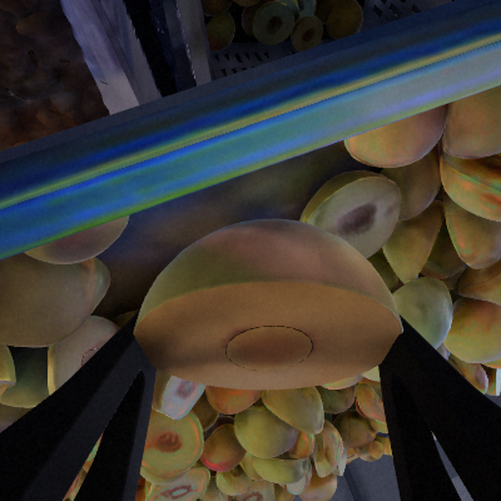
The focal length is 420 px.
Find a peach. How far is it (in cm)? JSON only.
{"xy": [345, 325], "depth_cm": 9.0}
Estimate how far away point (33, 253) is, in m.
0.172
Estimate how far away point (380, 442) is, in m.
0.527
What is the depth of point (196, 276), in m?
0.080
